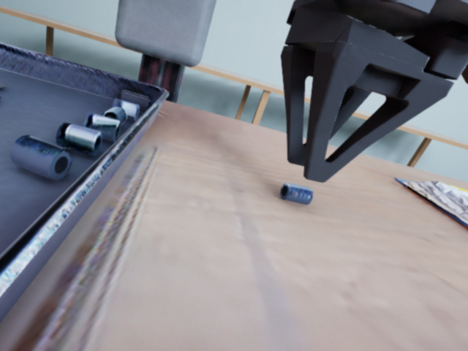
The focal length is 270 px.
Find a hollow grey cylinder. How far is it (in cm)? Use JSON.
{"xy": [39, 151], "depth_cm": 12.3}
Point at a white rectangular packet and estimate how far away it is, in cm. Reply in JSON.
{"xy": [449, 199], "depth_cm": 26.9}
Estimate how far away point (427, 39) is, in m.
0.13
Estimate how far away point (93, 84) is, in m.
0.31
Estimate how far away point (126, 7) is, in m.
0.47
